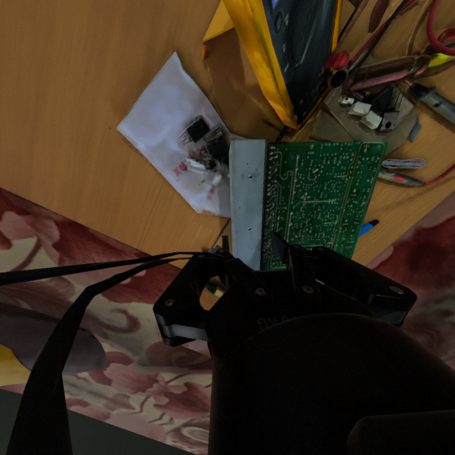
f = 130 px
Operator: Does the white paper at (170, 93) lie on the left-hand or right-hand side of the gripper?
Options: left | right
Robot: left
Operator: The yellow multimeter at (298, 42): lateral and vertical shift needed to align the TCP?
Options: 1 in right, 8 in down | 1 in left, 8 in up | 1 in right, 8 in up | 1 in left, 8 in down
Robot: 1 in right, 8 in up
Operator: Report fingertip-to-point (7, 45) range.
Options: 9 in | 17 in | 33 in
Robot: 17 in
Operator: How much do I need to move up or down, in my own frame, to center the gripper on the grey-beige flat sheet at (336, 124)?
Options: 6 in up | 6 in down
Robot: 6 in up
